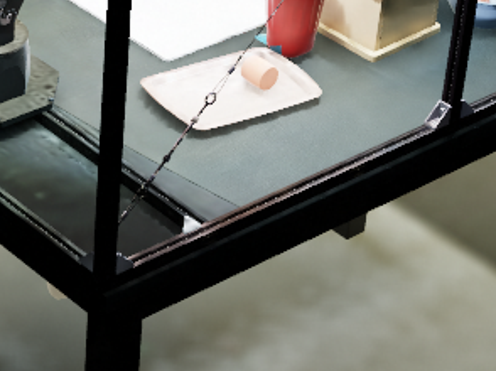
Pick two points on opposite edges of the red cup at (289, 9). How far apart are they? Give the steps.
True size ≈ 8.3 cm
Endpoints: (264, 12), (323, 6)
Apparent size = √((323 − 264)² + (12 − 6)²) = 59 px
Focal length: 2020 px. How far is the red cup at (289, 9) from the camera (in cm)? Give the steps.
Distance from the camera = focal length × true size / apparent size = 2020 × 8.3 / 59 = 284.2 cm
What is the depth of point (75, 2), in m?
2.974
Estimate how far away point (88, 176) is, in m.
2.603
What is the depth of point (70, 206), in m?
2.543
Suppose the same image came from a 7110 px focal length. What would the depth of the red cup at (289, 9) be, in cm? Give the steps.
Distance from the camera = focal length × true size / apparent size = 7110 × 8.3 / 59 = 1000.2 cm
